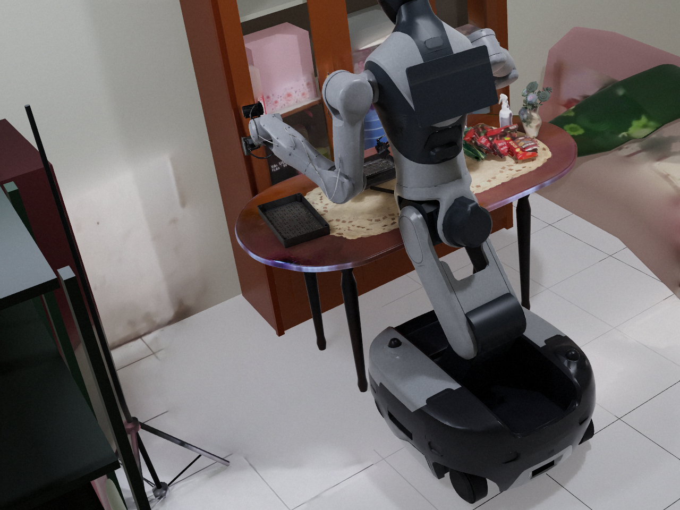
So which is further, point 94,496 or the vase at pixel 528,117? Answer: The vase at pixel 528,117
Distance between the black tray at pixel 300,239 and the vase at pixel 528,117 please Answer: 3.4 feet
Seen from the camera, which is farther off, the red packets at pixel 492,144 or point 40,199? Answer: The red packets at pixel 492,144
